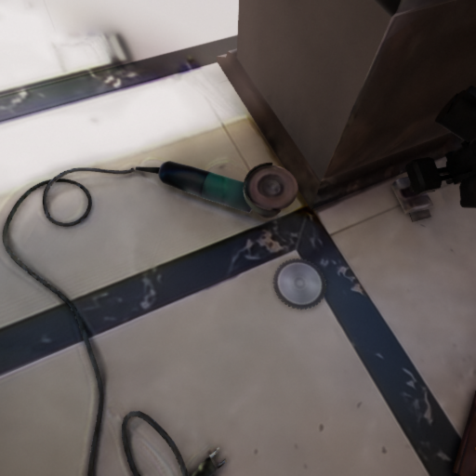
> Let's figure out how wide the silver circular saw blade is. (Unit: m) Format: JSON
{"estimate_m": 0.11}
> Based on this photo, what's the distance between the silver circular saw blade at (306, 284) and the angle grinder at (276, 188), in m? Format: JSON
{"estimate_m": 0.20}
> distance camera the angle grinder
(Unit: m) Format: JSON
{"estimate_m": 0.68}
